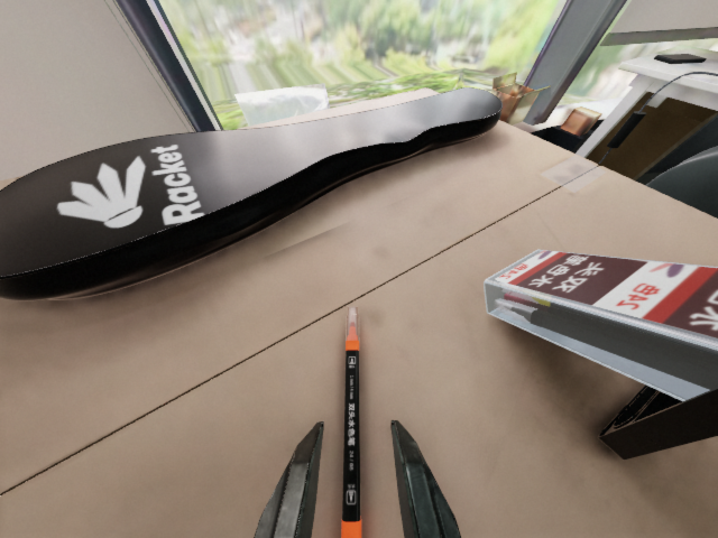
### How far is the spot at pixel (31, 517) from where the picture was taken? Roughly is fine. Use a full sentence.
In this image, the depth of the spot at pixel (31, 517) is roughly 12 centimeters.

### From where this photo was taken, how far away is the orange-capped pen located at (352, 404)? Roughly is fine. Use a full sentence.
The depth of the orange-capped pen located at (352, 404) is 14 centimeters.

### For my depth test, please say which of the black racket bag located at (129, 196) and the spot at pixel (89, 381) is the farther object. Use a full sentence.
For the black racket bag located at (129, 196) versus the spot at pixel (89, 381), the deeper object is the black racket bag located at (129, 196).

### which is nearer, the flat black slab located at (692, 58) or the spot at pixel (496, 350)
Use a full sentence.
Comparing the flat black slab located at (692, 58) with the spot at pixel (496, 350), the nearer to the camera is the spot at pixel (496, 350).

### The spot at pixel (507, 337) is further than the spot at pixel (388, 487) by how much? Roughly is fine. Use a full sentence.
How much farther the spot at pixel (507, 337) is than the spot at pixel (388, 487) from the camera: 5 centimeters.

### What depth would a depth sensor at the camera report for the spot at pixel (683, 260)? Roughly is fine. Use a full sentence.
The camera sees the spot at pixel (683, 260) at a depth of 22 centimeters.

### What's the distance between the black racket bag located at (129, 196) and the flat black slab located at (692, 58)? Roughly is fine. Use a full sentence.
distance from the black racket bag located at (129, 196) to the flat black slab located at (692, 58) is roughly 168 centimeters

